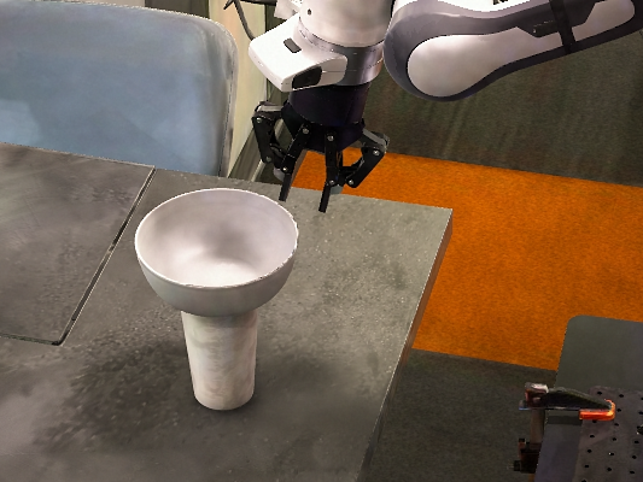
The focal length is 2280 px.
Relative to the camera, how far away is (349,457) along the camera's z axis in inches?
94.93

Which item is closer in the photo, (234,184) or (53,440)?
(53,440)

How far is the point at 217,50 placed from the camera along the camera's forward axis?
3.219 m

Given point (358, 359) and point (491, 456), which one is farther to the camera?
point (491, 456)

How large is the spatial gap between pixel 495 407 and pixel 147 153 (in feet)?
3.066

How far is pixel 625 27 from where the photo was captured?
2.028 m

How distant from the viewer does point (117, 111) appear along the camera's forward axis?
329.2 cm

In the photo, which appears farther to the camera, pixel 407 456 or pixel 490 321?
pixel 490 321

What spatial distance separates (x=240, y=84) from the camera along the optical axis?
4.283 meters

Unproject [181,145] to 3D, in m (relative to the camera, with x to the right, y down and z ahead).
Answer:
(-0.202, -0.139, 3.286)

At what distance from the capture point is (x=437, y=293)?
13.738 feet

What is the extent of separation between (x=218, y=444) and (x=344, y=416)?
0.141 m

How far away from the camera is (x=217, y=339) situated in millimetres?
2398

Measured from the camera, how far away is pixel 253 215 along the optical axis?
243.7cm

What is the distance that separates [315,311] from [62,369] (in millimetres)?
299

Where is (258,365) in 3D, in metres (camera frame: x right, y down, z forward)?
(-0.070, 0.139, 2.531)

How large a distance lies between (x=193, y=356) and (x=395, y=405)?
154.1 centimetres

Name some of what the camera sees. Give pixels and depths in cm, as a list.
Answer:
- white bowl (243, 271): 241.7 cm
